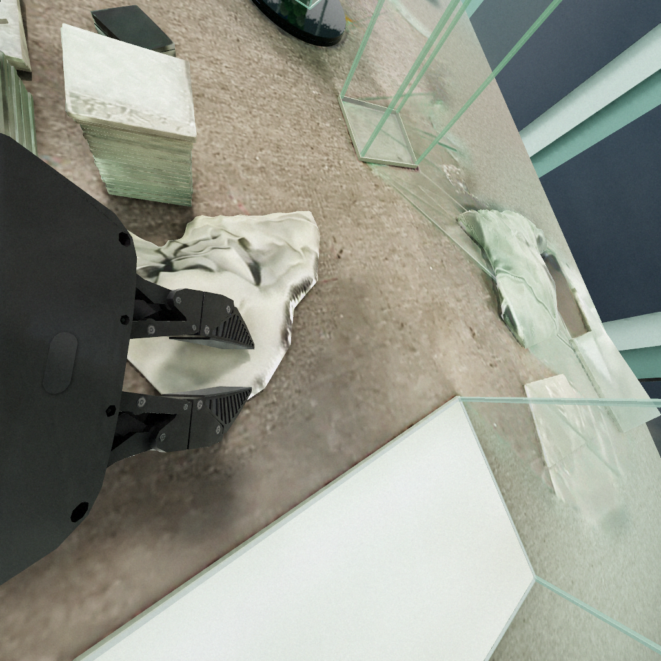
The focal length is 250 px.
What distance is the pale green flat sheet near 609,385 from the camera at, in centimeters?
52.3
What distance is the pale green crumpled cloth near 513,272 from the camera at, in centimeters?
43.6
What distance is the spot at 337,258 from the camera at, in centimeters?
31.7
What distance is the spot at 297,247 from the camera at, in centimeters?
27.6
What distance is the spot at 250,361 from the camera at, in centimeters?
21.8
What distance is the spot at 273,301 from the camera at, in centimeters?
23.7
